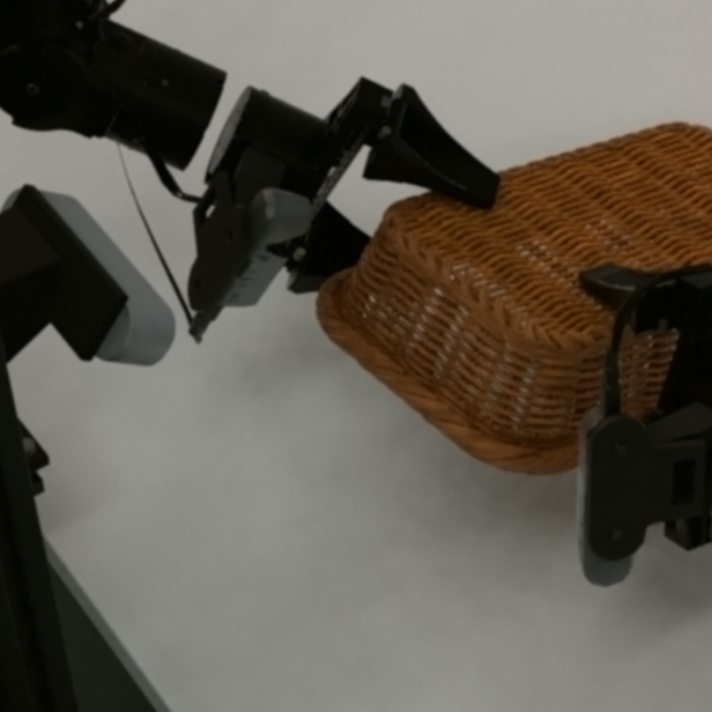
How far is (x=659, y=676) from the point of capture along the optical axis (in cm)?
143.6

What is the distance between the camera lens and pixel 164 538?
59.68 inches

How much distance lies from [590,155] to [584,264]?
0.378 ft

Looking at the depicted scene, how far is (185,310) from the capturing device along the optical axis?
1.57 m

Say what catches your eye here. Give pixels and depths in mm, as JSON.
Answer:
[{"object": "brown wicker basket", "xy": [557, 213], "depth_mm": 1499}]

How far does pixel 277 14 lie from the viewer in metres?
1.80

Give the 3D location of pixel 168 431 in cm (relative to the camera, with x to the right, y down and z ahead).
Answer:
(-10.3, 4.1, 156.7)

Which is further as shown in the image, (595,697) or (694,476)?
(595,697)

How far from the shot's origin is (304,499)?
1.53 meters

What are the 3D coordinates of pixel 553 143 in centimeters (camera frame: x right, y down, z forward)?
(11.7, -12.6, 170.5)

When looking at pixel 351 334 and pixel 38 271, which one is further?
pixel 351 334

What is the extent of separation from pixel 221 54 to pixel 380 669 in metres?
0.48

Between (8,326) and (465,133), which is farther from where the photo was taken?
(465,133)

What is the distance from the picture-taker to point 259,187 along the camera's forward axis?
146.0 centimetres

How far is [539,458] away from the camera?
140.5cm

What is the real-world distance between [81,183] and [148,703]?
28.96 inches

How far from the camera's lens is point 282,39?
5.849 ft

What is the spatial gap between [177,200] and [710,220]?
1.115 feet
